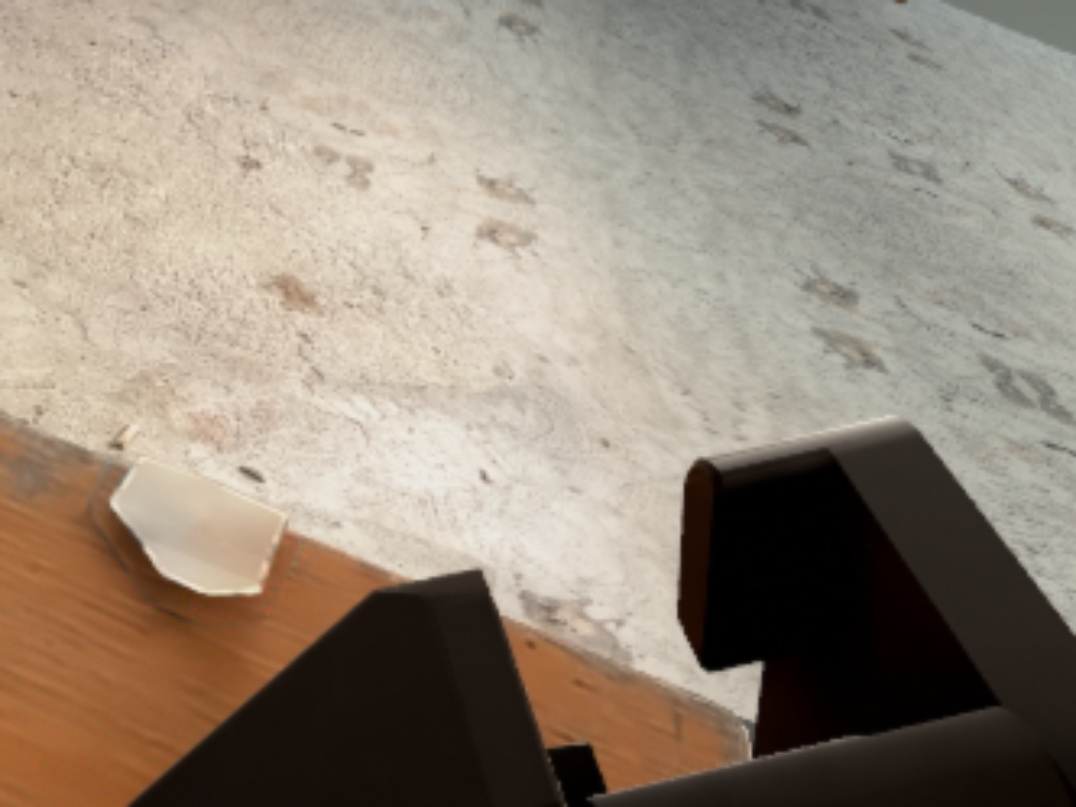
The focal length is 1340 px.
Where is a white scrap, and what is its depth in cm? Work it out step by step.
Position in the image: (186, 526)
Edge pixels: (110, 496), (272, 561)
Size in pixels = √((272 - 110)² + (561 - 496)²) = 175 px
Actual size ≈ 2.4 cm
Distance from the camera = focal length × actual size / size in pixels = 1340 × 2.4 / 175 = 18.4 cm
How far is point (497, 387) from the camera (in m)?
1.661
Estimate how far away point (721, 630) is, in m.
0.092
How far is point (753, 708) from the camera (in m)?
1.347
